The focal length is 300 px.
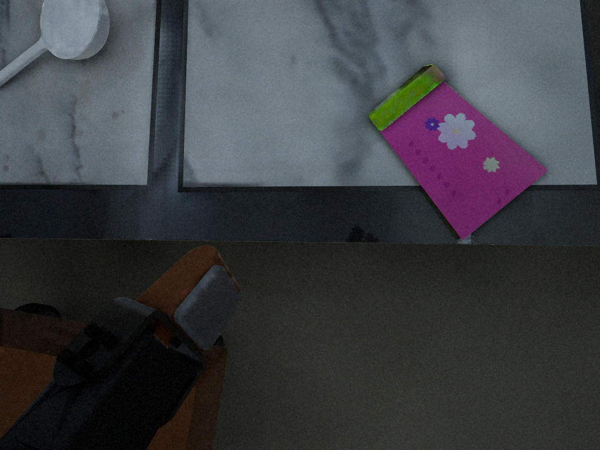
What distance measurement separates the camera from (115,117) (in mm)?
430

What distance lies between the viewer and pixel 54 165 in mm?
430

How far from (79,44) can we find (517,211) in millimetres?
657

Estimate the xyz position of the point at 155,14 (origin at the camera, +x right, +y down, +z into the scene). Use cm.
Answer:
(-21.3, -30.9, 43.8)

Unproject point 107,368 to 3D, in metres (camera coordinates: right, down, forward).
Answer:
(-0.052, 0.039, 0.080)

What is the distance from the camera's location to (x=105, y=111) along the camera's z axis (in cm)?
43.1

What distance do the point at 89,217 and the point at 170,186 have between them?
0.411ft

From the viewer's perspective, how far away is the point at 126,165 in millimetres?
423

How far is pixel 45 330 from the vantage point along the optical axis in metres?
0.553

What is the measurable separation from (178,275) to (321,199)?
1.006 feet

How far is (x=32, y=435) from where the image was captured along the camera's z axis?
7.3cm

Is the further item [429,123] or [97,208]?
[97,208]

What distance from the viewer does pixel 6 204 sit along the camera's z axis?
0.431 meters

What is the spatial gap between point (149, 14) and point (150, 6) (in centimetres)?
1.3

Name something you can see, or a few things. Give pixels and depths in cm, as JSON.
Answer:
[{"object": "flat pink packet", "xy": [462, 137], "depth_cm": 38.9}, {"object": "white ladle", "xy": [88, 20], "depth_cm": 43.7}]

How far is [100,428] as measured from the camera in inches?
3.04

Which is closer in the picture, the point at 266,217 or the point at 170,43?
the point at 266,217

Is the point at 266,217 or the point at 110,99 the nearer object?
the point at 266,217
